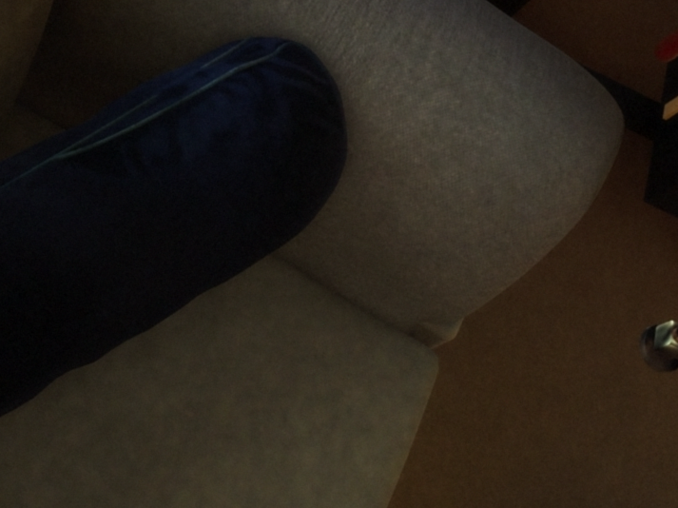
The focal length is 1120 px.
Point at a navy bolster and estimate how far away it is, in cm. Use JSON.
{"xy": [264, 125], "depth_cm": 102.5}
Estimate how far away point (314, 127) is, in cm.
105.6
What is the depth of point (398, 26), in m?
1.136
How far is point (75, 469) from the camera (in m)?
1.147
